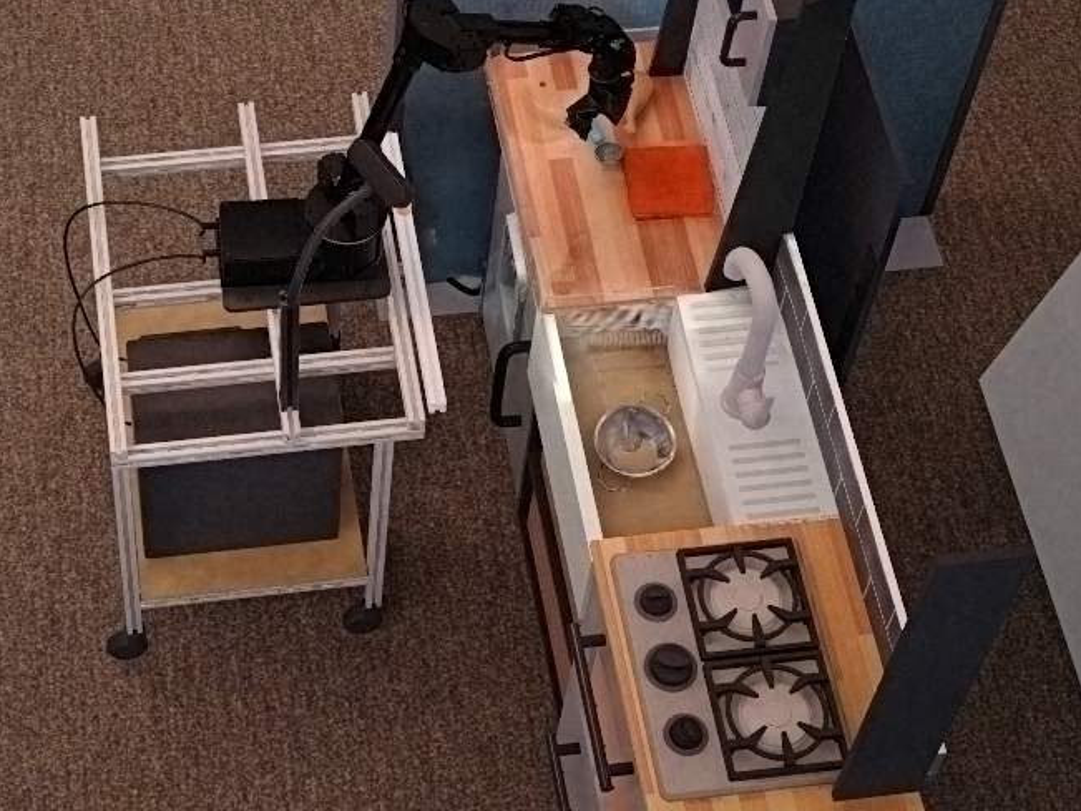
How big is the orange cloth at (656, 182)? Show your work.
Physical size: about 10.7 cm
Edges: (626, 184), (712, 180)
Size in pixels = sqrt((712 - 626)^2 + (184 - 180)^2) = 86 px
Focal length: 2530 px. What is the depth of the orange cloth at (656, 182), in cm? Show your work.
Depth = focal length * physical size / size in pixels = 2530 * 10.7 / 86 = 314.8 cm
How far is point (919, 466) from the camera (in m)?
3.53
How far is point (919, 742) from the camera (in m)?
2.56
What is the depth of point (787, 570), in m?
2.81
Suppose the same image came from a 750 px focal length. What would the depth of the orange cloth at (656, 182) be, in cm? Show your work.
Depth = focal length * physical size / size in pixels = 750 * 10.7 / 86 = 93.3 cm
